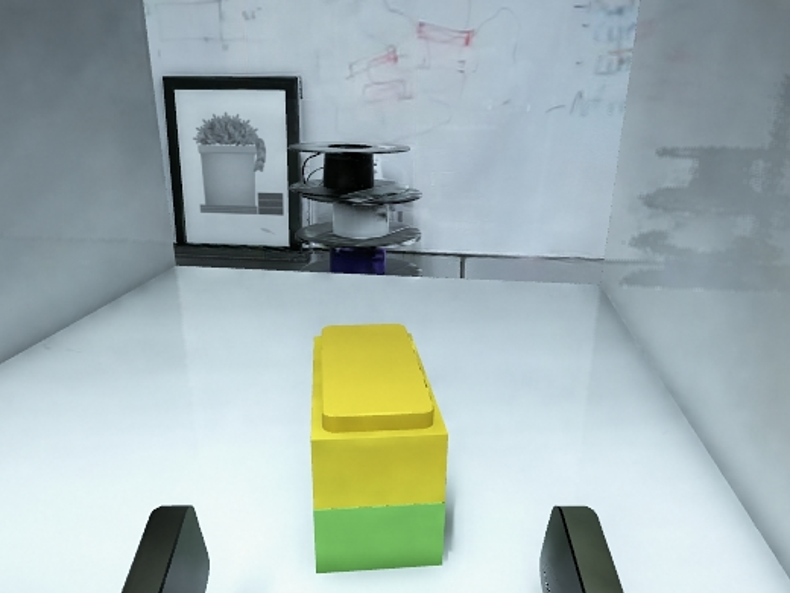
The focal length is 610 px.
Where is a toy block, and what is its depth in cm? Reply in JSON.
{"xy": [386, 453], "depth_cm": 14.1}
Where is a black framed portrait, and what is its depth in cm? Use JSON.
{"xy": [216, 161], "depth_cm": 119.4}
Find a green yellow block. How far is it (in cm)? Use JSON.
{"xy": [398, 529], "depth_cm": 14.9}
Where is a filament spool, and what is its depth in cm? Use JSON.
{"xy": [336, 181], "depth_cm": 97.9}
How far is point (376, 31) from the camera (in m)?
1.093
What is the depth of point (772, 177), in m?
0.170
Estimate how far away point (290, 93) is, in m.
1.136
